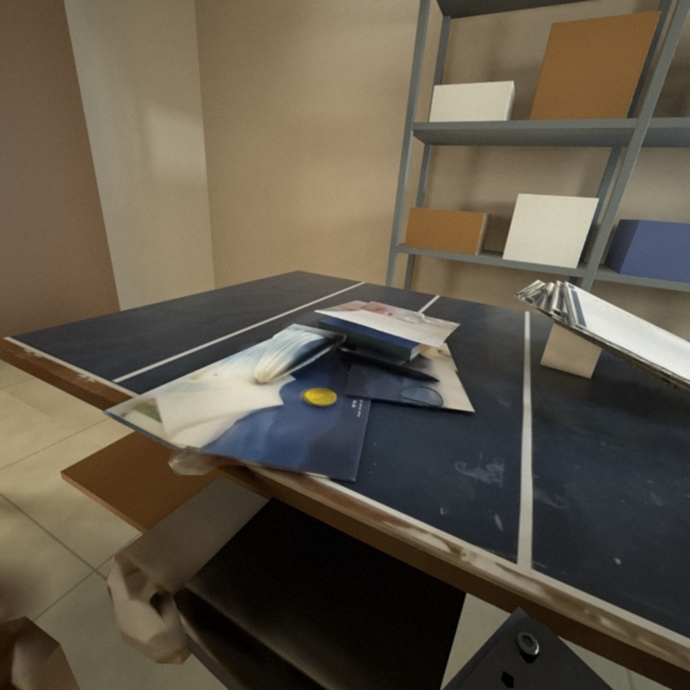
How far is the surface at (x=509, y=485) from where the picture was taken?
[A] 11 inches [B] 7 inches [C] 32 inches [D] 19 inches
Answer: A
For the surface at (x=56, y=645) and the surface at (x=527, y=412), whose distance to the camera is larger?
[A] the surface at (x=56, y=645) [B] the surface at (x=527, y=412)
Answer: A
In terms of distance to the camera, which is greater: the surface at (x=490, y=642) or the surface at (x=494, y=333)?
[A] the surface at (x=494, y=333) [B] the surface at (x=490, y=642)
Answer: A
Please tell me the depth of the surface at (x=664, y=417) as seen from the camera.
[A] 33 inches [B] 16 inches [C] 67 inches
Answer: B
